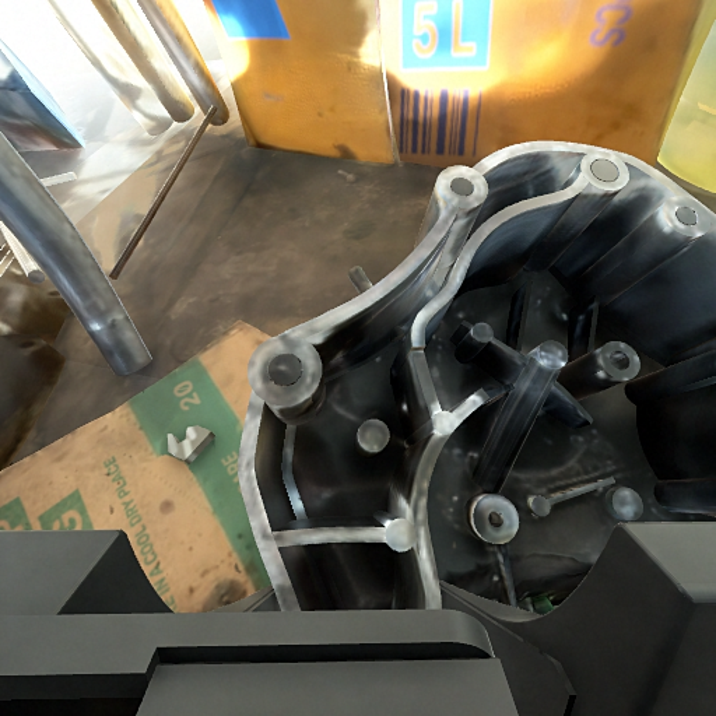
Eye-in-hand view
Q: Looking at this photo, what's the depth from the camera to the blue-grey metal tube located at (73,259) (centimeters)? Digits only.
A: 37
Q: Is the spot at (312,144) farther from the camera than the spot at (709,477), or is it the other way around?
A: spot at (312,144)
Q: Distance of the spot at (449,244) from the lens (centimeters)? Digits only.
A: 19
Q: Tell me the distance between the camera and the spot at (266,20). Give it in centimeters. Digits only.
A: 56
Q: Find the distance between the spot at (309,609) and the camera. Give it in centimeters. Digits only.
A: 13
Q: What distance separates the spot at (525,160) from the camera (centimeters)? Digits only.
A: 18
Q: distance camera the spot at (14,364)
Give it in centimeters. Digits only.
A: 42
